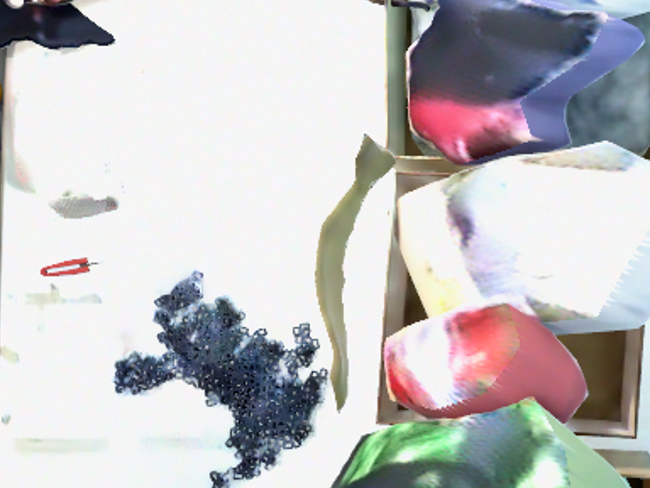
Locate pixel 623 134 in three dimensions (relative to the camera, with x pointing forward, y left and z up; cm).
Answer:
(128.5, -35.6, 13.0)

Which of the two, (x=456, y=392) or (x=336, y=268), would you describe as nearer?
(x=456, y=392)

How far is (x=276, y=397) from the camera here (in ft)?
4.86

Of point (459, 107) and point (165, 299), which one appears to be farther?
point (165, 299)

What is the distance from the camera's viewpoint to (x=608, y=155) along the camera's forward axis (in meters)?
1.14

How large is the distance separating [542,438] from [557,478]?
0.153 ft

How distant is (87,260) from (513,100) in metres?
0.66

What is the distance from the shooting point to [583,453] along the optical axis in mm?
1105

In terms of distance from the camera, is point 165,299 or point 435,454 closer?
point 435,454

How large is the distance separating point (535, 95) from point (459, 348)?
29.4 cm

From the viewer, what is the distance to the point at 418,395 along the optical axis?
118.0 centimetres

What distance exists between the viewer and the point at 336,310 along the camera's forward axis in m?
1.25

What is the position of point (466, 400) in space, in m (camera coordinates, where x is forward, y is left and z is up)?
(1.149, -0.151, -0.167)

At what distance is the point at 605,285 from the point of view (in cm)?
111.2

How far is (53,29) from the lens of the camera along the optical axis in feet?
5.17

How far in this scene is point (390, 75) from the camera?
1322 mm

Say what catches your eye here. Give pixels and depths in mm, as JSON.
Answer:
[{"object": "dark pouch", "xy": [486, 66], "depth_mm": 1230}]

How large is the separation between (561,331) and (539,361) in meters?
0.06
